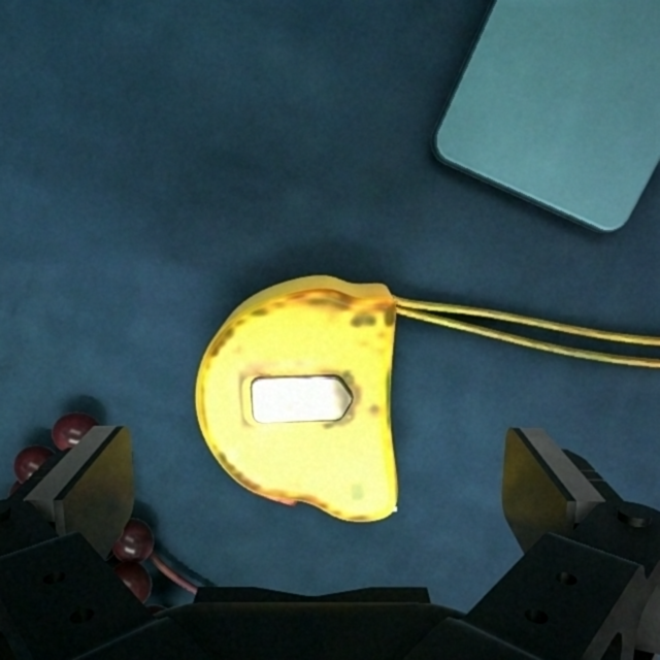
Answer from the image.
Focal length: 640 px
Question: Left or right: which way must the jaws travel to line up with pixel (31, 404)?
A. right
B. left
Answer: B. left

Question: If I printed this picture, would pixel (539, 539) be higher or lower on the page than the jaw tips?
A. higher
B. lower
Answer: B. lower

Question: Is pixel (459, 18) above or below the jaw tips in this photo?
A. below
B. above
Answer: B. above

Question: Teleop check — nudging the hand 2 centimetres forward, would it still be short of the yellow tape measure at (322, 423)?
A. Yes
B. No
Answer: A. Yes

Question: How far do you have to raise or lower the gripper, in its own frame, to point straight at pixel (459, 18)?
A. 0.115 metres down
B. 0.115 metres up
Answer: B. 0.115 metres up

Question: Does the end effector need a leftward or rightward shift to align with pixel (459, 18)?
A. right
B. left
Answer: A. right

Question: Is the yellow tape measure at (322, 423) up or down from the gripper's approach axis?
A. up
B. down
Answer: B. down

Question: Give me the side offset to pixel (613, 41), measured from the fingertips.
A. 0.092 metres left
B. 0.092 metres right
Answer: B. 0.092 metres right

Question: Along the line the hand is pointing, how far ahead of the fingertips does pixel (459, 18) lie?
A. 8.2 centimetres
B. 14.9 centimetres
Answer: A. 8.2 centimetres

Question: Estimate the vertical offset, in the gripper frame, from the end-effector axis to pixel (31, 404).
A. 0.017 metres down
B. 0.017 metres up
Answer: A. 0.017 metres down

